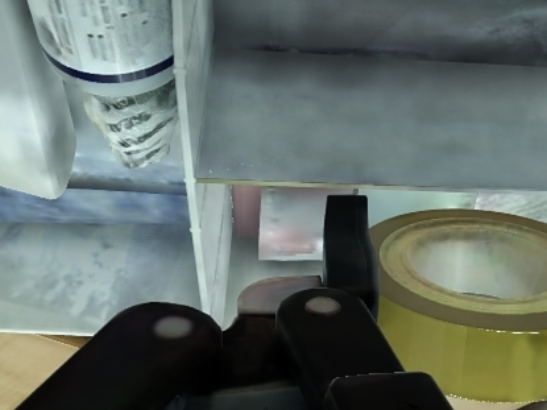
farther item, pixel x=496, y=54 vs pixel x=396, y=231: Pixel x=496, y=54
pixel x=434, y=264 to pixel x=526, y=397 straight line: 3.6 centimetres
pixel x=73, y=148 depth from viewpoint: 26.2 centimetres
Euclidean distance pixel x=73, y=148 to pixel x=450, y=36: 10.7 centimetres
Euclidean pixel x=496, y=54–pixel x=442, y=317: 8.9 centimetres
